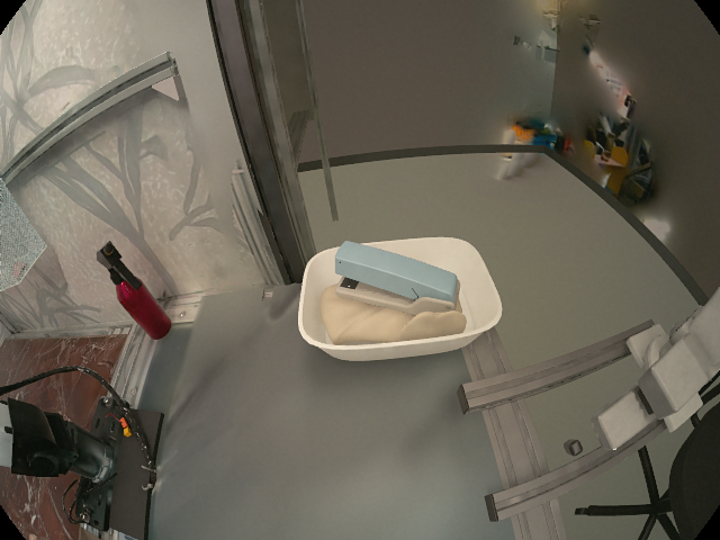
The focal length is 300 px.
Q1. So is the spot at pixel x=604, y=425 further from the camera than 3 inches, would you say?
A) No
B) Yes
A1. B

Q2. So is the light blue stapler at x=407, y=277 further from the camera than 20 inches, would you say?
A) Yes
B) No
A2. B

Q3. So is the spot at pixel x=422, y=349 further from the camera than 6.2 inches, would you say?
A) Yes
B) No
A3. A

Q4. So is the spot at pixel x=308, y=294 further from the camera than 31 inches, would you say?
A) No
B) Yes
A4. A

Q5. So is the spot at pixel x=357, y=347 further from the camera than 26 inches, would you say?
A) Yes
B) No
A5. B

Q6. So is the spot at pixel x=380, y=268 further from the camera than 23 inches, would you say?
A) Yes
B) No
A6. B

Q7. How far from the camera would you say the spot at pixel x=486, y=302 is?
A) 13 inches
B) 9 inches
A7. A

